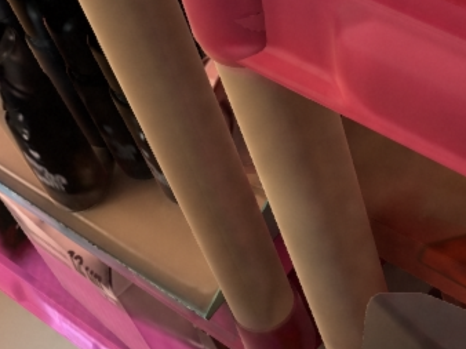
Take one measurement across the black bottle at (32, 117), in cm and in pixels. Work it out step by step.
True span ≈ 3.4 cm
Edge pixels: (5, 136), (61, 98)
Span in pixels = sqrt((61 - 5)^2 + (136 - 98)^2) = 68 px
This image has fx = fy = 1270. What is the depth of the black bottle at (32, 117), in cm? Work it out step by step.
Distance from the camera = focal length * true span / span in pixels = 1270 * 3.4 / 68 = 63.5 cm
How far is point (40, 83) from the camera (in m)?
0.61
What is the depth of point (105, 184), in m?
0.68
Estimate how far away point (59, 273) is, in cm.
99.1
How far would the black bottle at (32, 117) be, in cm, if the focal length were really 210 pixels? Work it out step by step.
Distance from the camera = focal length * true span / span in pixels = 210 * 3.4 / 68 = 10.5 cm
